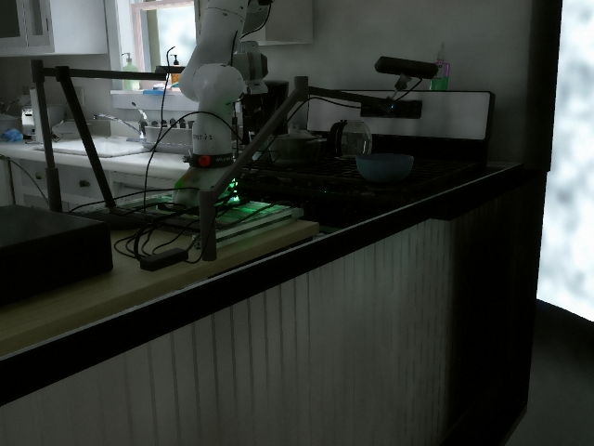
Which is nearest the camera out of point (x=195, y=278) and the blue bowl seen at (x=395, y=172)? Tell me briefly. Should be point (x=195, y=278).
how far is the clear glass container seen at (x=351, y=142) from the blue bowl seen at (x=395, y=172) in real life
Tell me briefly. Around 0.5 metres, point to point.
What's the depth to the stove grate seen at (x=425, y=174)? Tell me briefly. Estimated at 1.9 metres.
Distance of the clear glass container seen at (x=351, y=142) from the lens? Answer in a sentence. It's roughly 2.2 metres from the lens.
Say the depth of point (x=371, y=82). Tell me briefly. About 2.5 metres from the camera.
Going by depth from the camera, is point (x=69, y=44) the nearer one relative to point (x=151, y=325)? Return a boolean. false
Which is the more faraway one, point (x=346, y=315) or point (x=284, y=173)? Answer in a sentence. Point (x=284, y=173) is more distant.
